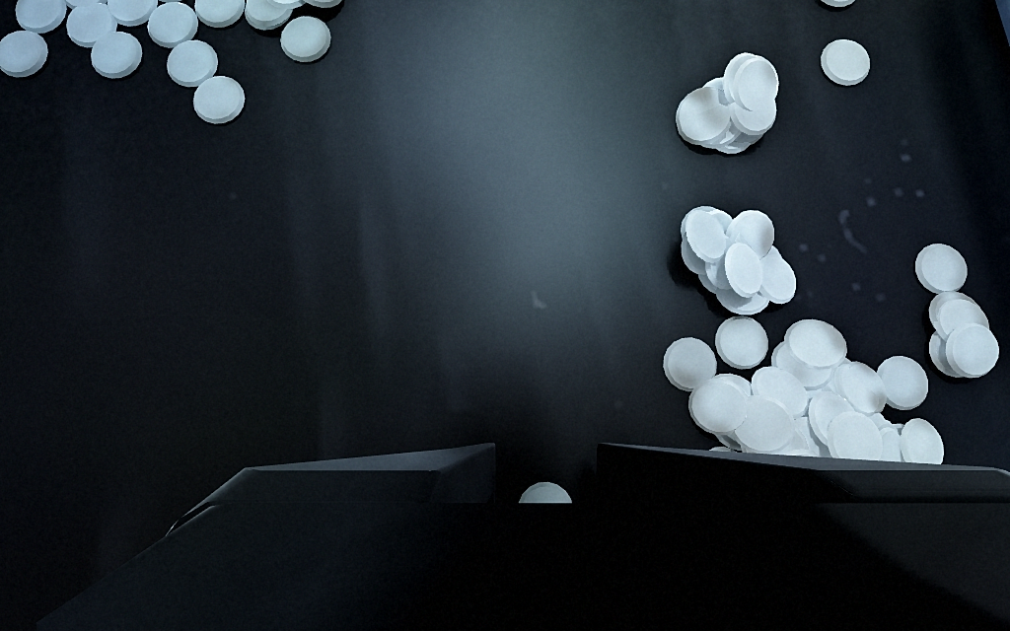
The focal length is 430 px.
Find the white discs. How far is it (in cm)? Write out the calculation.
Pixel: (739, 269)
Opposite edges: (712, 207), (758, 312)
Size in pixels = √((758 - 712)² + (312 - 207)²) = 115 px
True size ≈ 3.4 cm
Depth = focal length × true size / size in pixels = 430 × 3.4 / 115 = 12.7 cm
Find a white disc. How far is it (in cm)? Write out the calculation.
Pixel: (900, 376)
Opposite edges: (896, 356), (912, 408)
Size in pixels = √((912 - 896)² + (408 - 356)²) = 54 px
True size ≈ 1.6 cm
Depth = focal length × true size / size in pixels = 430 × 1.6 / 54 = 12.7 cm
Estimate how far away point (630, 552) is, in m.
0.028
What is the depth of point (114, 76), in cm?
13.5
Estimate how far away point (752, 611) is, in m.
0.025
